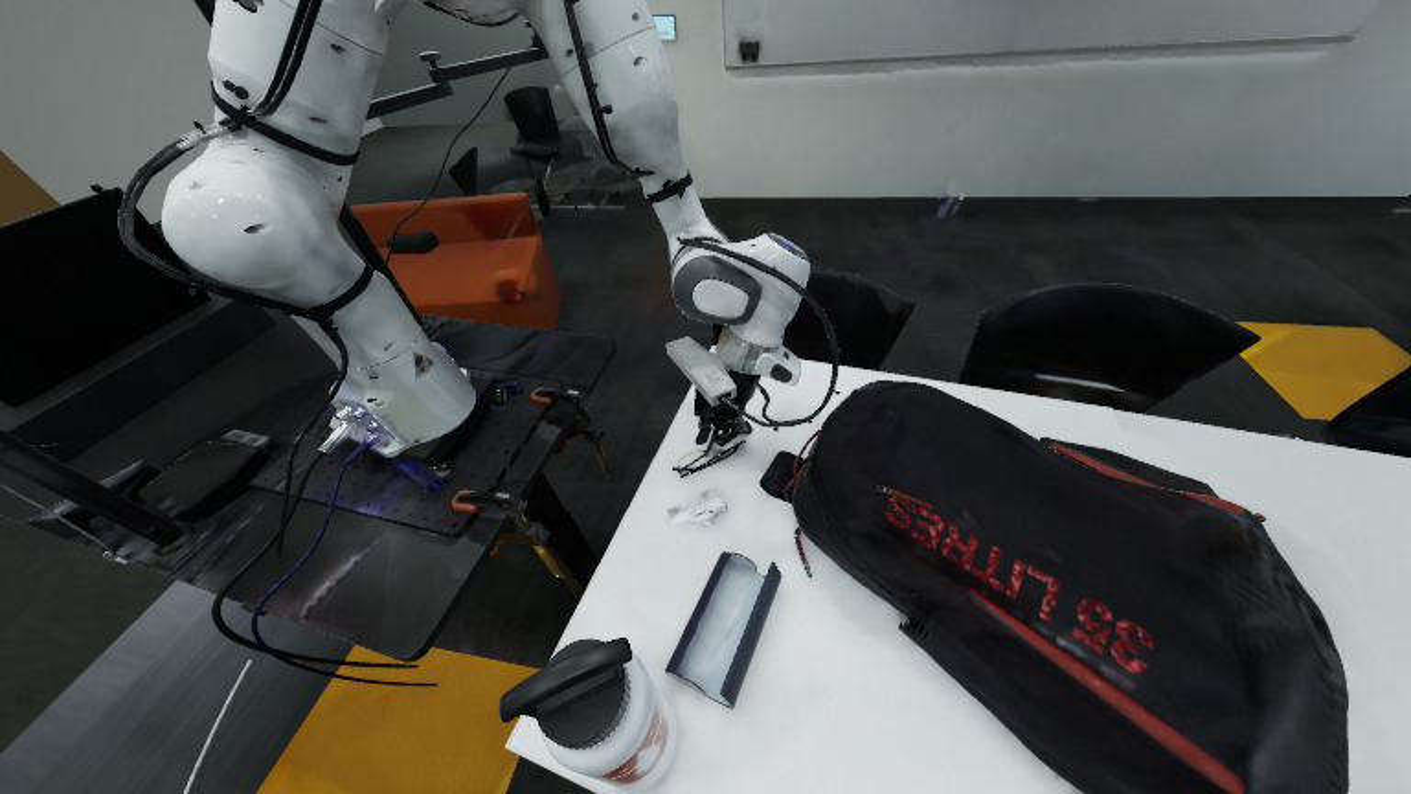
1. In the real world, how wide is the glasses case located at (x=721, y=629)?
About 9.0 cm across.
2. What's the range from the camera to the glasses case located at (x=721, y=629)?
Close to 56.9 cm.
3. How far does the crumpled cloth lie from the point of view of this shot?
Depth: 67.6 cm.
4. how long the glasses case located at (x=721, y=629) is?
I make the glasses case located at (x=721, y=629) about 17.2 cm.
